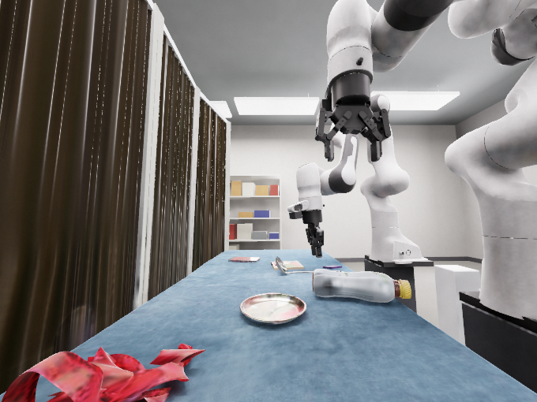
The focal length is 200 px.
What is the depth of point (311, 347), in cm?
30.0
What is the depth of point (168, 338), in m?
0.326
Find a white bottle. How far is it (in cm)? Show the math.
Pixel: (370, 290)
Endpoints: (355, 297), (357, 271)
Apparent size = √((357 - 355)² + (297 - 271)²) = 26 px
Physical size ≈ 5.7 cm
Depth = focal length × physical size / apparent size = 200 × 5.7 / 26 = 43.8 cm
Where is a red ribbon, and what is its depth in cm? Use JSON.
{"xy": [88, 389], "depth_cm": 18.9}
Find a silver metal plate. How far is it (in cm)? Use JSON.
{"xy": [287, 304], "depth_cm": 44.9}
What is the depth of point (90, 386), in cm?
19.1
